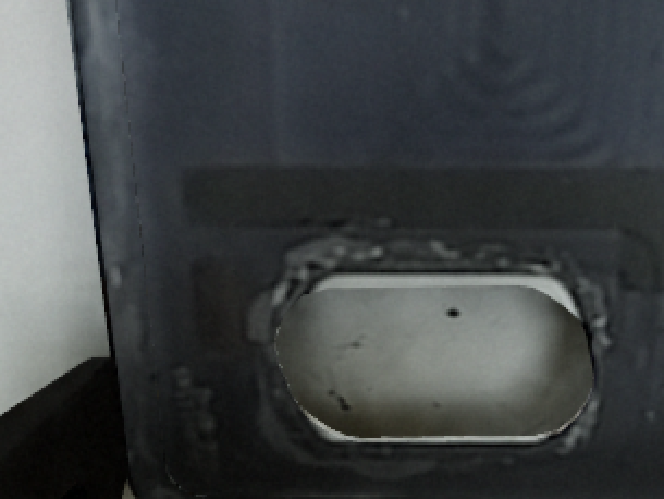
pixel (x=48, y=199) observed depth (centimetres) ... 12.8
pixel (x=157, y=282) camera distance (centimetres) ... 10.7
camera-to-gray phone back cover at (x=445, y=59) distance (centimetres) ... 9.3
pixel (x=51, y=354) depth value (centimetres) ... 13.8
pixel (x=92, y=253) depth estimate (centimetres) ... 13.1
depth to pixel (x=506, y=120) (centimetres) ... 9.5
depth at pixel (x=281, y=480) (centimetres) ... 11.5
